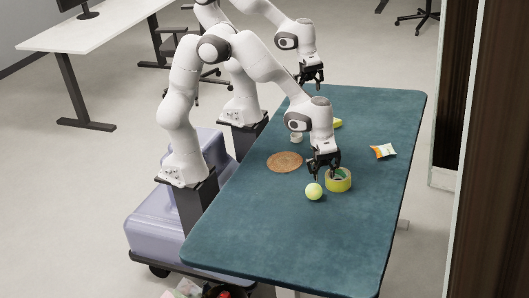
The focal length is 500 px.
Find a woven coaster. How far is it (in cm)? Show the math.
Location: (278, 163)
Endpoints: (266, 164), (303, 159)
Size in the image = √((303 − 266)² + (164 − 159)²) = 37 px
Physical size ≈ 15.7 cm
Depth = focal length × physical size / size in the image = 500 × 15.7 / 37 = 212.2 cm
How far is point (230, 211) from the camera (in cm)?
190.4
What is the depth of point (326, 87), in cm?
268.2
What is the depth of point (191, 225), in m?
2.20
